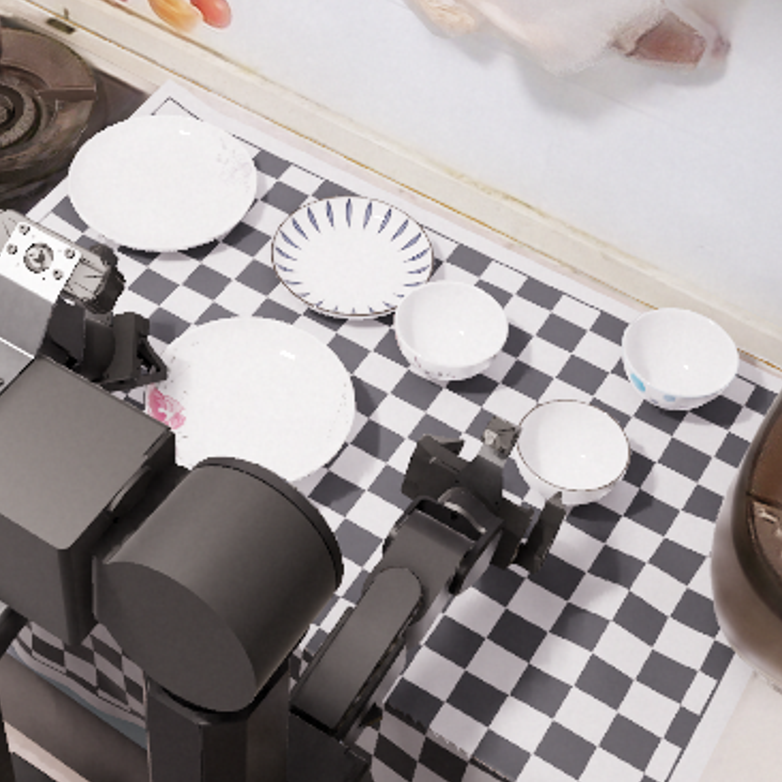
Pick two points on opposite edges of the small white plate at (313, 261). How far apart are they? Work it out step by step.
Actual size ≈ 17.8 cm
Edge pixels: (271, 257), (433, 257)
Size in pixels = 433 − 271 = 162 px
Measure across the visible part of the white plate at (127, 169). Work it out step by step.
Actual size ≈ 21.4 cm
Edge pixels: (68, 183), (256, 183)
Size in pixels = 256 − 68 = 188 px
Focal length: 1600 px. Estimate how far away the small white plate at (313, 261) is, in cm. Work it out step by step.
Depth = focal length × actual size ÷ size in pixels = 1600 × 17.8 ÷ 162 = 175.8 cm
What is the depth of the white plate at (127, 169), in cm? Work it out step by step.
Depth = focal length × actual size ÷ size in pixels = 1600 × 21.4 ÷ 188 = 182.1 cm
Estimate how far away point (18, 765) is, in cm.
207.3
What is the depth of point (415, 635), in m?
1.326
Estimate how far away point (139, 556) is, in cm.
93.2
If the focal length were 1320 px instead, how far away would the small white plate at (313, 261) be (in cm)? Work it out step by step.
Depth = focal length × actual size ÷ size in pixels = 1320 × 17.8 ÷ 162 = 145.0 cm
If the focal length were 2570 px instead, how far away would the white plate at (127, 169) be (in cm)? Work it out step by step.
Depth = focal length × actual size ÷ size in pixels = 2570 × 21.4 ÷ 188 = 292.5 cm
